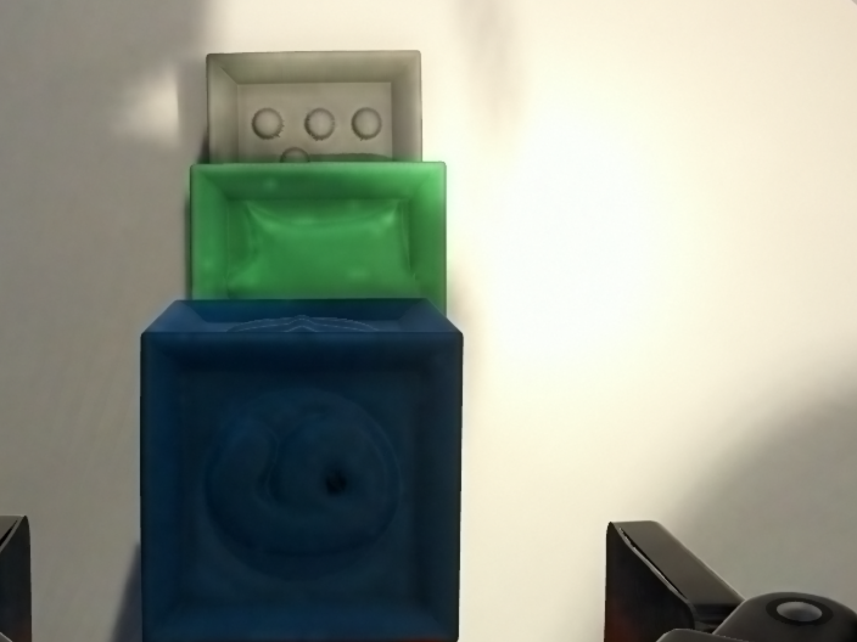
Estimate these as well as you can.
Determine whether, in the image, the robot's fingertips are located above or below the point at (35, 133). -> below
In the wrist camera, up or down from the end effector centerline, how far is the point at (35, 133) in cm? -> 6.8 up
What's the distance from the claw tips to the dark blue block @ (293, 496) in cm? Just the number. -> 3.9
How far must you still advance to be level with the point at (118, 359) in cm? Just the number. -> 19.8
